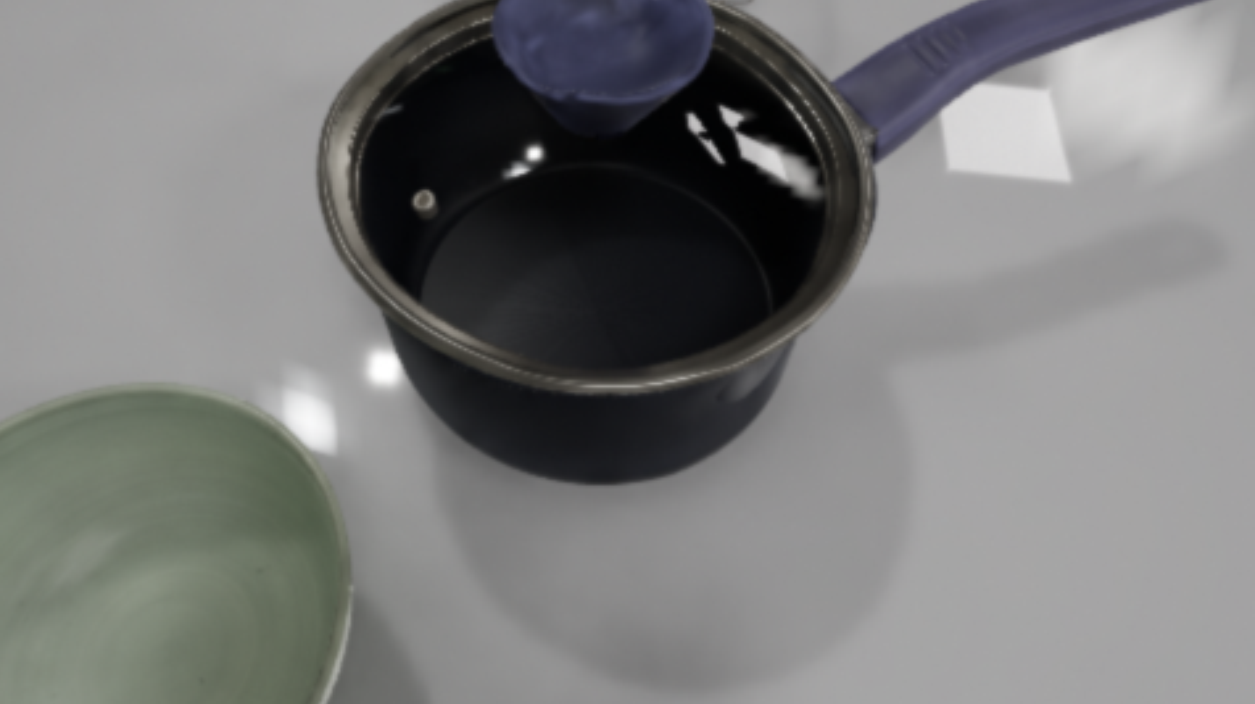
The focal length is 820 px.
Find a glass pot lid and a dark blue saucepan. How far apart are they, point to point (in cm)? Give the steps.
Glass pot lid: pixel (504, 119), depth ≈ 23.3 cm
Dark blue saucepan: pixel (1003, 35), depth ≈ 27.6 cm
Gap across the image ≈ 16.7 cm
Depth gap = 27.6 − 23.3 = 4.3 cm
Straight-line distance = √(gap across the image² + depth gap²) = √(16.7² + 4.3²) = 17.2 cm
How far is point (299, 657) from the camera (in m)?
0.247
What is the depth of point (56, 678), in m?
0.245
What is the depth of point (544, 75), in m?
0.215
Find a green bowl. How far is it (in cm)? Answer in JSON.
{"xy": [148, 665], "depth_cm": 24.9}
